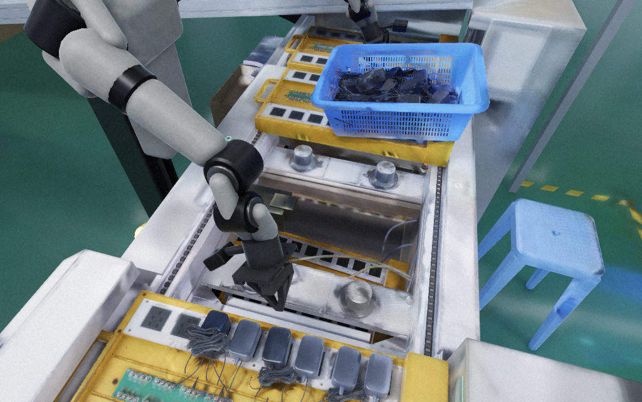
Q: closer to camera: the blue basket at <452, 103> or the blue stool at <558, 231>?
A: blue basket
Q: How much farther from the camera is the metal cylinder at <301, 156> than the spot at <96, 78>? Answer in cm.
A: 64.4
Q: How much distance separates the camera from the spot at <166, 93>? Answer in cm.
A: 46.0
Q: How far does the blue stool at <558, 231> sit from the spot at <166, 93>? Answer in cm.
A: 122.4
Q: Depth estimate for the spot at <357, 19>, please. Answer in cm.
A: 106.8
